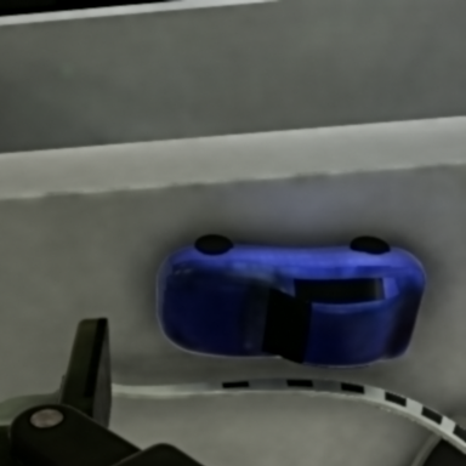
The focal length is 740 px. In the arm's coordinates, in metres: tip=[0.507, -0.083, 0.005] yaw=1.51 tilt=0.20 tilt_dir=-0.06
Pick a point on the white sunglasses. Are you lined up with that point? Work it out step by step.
White sunglasses: pixel (448, 435)
Where the gripper would land: (287, 291)
Gap right in the image ≈ 0.046 m
Gap up in the image ≈ -0.040 m
Image right, in the arm's axes = (cos(yaw), sin(yaw)) = (cos(1.51), sin(1.51)) = (0.061, 0.998)
Image up, in the arm's axes = (-sin(yaw), cos(yaw)) = (-0.998, 0.061)
Move = gap right × image right + gap up × image up = 0.046 × (0.061, 0.998) + (-0.040) × (-0.998, 0.061) = (0.043, 0.043) m
New position = tip + move = (0.507, -0.083) + (0.043, 0.043) = (0.550, -0.040) m
Distance to move = √(0.043² + 0.043²) = 0.061 m
Lined up (within 0.02 m)? 0.061 ≥ 0.02, so no
